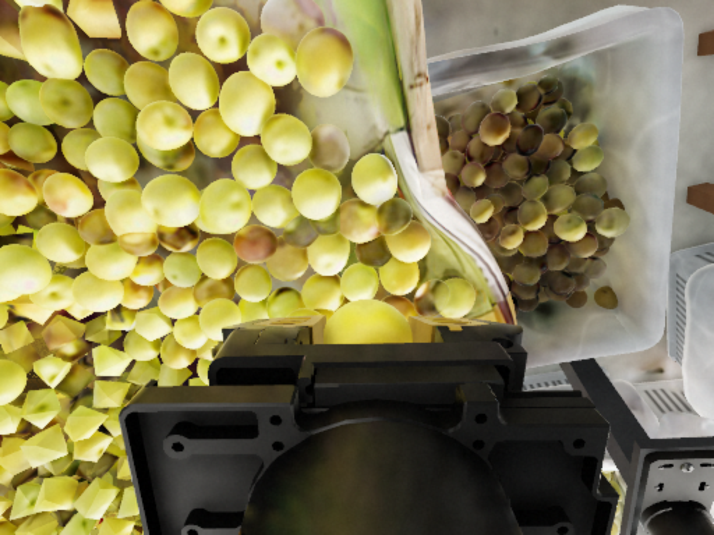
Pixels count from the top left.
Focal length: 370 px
the yellow plum at x=328, y=67-the surface at x=214, y=322 closer to camera = the yellow plum at x=328, y=67
the yellow-green plum at x=322, y=197 distance to camera = 29 cm
shallower of the surface at x=233, y=400 and the surface at x=497, y=56 = the surface at x=233, y=400
the yellow-green plum at x=322, y=197 → the surface at x=321, y=289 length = 9 cm
the surface at x=14, y=96 distance to camera = 29 cm
